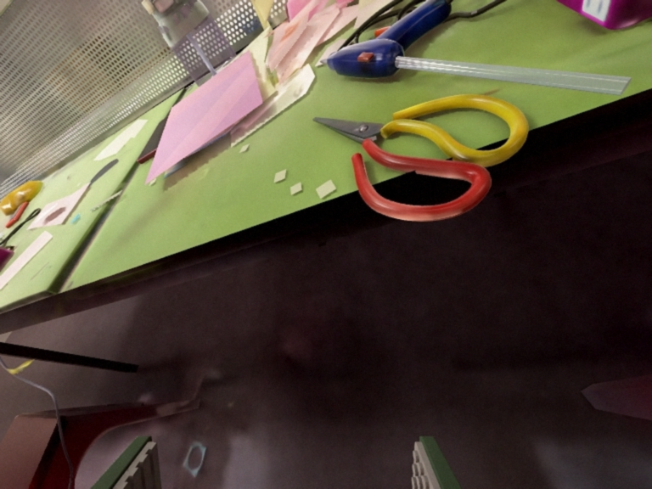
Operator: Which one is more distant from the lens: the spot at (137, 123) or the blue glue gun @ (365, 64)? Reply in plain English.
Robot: Seen from the camera, of the spot at (137, 123) and the blue glue gun @ (365, 64) the further one is the spot at (137, 123).
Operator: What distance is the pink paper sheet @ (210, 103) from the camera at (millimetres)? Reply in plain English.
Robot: In this image, the depth of the pink paper sheet @ (210, 103) is roughly 441 millimetres.
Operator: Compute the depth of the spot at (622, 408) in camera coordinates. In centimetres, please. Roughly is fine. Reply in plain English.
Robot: In this image, the depth of the spot at (622, 408) is roughly 54 centimetres.
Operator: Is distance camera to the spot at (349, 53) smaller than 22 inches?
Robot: Yes.
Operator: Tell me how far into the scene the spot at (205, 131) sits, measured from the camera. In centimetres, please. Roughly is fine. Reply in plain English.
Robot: In camera coordinates, the spot at (205, 131) has a depth of 38 centimetres.
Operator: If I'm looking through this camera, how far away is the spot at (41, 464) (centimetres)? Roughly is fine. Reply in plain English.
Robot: From where the picture was taken, the spot at (41, 464) is about 74 centimetres away.
